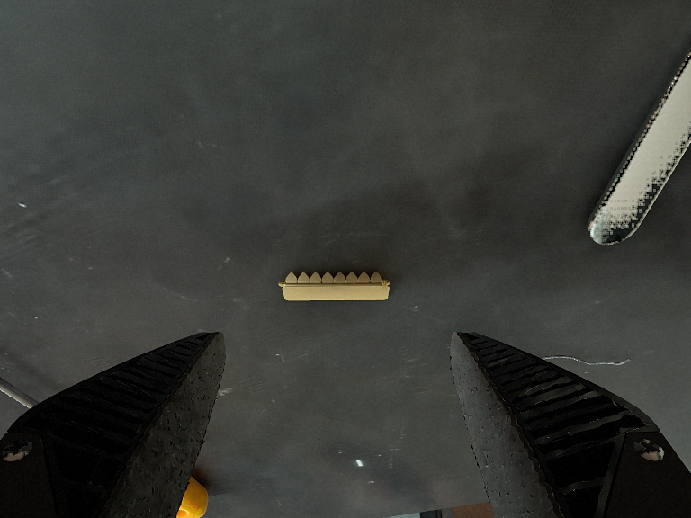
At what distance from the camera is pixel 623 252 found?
6.28 inches

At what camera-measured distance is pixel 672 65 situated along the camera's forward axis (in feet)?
0.388

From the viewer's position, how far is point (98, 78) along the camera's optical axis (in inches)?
4.72

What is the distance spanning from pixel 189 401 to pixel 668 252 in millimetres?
145

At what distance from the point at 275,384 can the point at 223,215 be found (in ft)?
0.290

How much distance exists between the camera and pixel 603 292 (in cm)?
17.2

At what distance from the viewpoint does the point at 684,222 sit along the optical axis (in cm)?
15.1

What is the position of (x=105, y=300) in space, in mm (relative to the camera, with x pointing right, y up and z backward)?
(-80, -14, -174)

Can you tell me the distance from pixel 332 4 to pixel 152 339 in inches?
5.24

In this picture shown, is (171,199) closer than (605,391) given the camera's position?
No

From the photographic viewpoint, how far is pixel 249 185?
0.141 m

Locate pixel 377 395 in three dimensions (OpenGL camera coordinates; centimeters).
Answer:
(1.3, -5.7, -21.6)

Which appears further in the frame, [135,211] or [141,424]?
[135,211]

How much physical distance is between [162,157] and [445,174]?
2.93 inches

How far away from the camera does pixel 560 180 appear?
140mm

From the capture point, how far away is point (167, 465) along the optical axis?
0.342ft

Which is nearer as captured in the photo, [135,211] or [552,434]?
[552,434]
